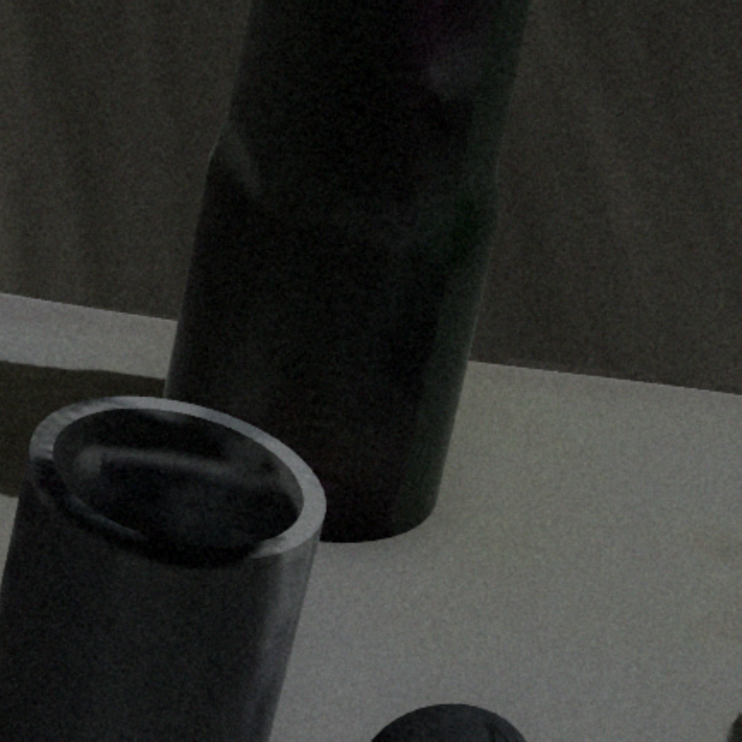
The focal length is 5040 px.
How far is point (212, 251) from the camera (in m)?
0.648
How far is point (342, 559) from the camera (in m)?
0.652
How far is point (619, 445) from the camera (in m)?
0.692
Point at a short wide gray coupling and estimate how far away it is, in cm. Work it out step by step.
Position in the image: (200, 535)
Edges: (7, 557), (300, 618)
Size in pixels = √((300 - 7)² + (618 - 557)²) = 299 px
True size ≈ 3.4 cm
Distance = focal length · true size / size in pixels = 5040 · 3.4 / 299 = 57.3 cm
